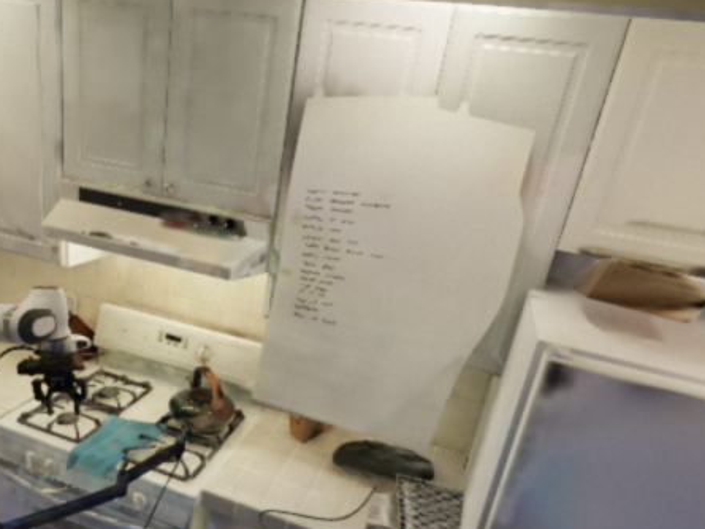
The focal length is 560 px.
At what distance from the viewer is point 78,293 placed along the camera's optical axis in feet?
7.37

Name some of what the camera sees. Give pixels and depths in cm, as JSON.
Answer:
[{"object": "dark bag", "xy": [382, 458], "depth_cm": 181.1}, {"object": "cabinet door", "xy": [30, 19], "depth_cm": 170.0}]

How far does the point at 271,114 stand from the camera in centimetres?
160.6

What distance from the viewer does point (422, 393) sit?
1624mm

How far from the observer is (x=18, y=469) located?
5.407 feet

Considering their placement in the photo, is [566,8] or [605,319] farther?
[566,8]

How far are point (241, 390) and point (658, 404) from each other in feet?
4.64

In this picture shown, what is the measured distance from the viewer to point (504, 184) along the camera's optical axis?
1.50m

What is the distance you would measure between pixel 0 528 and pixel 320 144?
3.883 feet

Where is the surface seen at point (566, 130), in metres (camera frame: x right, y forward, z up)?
(0.496, 1.468, 0.309)

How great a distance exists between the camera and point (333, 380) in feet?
5.48

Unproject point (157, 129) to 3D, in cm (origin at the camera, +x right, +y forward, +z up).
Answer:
(-59.8, 168.7, 41.0)

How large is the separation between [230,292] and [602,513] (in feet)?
4.65

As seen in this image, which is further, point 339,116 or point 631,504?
point 339,116

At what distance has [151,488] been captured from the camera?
154.4 centimetres

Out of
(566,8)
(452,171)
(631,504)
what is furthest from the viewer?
(566,8)

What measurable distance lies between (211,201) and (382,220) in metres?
0.53

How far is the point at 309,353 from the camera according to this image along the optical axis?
1675 mm
